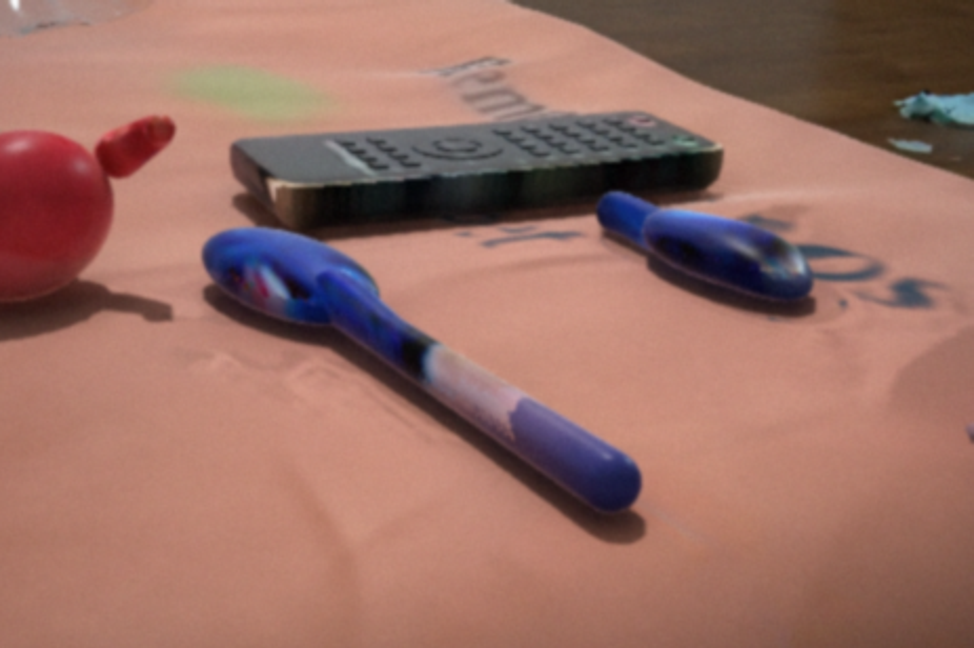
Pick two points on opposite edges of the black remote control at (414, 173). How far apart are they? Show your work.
Real size ≈ 17.0 cm
Edge pixels: (244, 186), (723, 152)
Size in pixels = √((723 - 244)² + (186 - 152)²) = 480 px
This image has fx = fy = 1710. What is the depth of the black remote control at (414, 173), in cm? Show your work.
Depth = focal length × real size / size in pixels = 1710 × 17.0 / 480 = 60.6 cm
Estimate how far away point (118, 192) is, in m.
0.58
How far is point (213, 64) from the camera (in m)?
0.77
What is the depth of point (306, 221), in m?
0.55
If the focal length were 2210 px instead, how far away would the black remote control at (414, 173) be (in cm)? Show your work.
Depth = focal length × real size / size in pixels = 2210 × 17.0 / 480 = 78.3 cm
